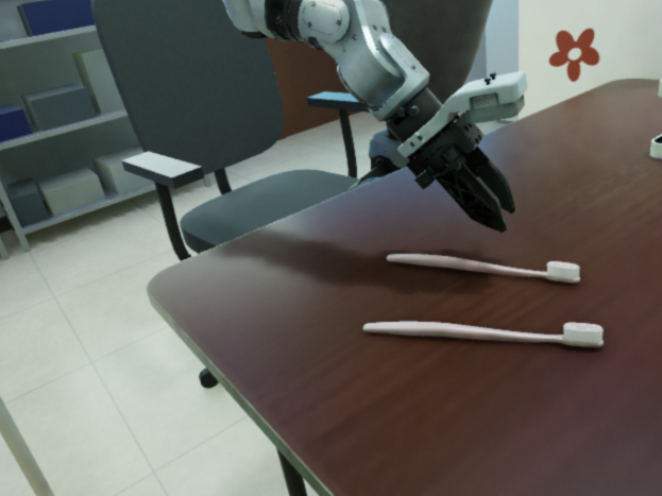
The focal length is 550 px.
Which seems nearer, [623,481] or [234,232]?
[623,481]

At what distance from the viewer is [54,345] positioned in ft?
6.328

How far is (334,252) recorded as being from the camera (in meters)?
0.618

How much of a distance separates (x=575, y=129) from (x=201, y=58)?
1.016m

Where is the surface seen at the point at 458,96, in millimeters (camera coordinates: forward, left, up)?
(450, -104, 124)

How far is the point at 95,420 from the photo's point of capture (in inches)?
61.01

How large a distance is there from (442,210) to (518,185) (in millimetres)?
114

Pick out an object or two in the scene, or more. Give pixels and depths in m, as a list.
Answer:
- toothbrush [571,338]: 0.416 m

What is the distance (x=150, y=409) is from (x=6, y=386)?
1.850 feet

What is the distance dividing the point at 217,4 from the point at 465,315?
132.5 cm

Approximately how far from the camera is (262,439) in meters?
1.390

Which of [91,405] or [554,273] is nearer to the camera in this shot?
[554,273]

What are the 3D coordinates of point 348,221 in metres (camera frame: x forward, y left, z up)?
(0.686, -0.021, 0.033)

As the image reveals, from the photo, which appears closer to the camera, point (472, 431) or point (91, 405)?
point (472, 431)

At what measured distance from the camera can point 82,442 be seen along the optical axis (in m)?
1.478

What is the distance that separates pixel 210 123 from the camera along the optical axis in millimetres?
1526

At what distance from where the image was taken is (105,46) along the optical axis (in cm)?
133.4

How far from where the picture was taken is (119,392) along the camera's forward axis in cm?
164.3
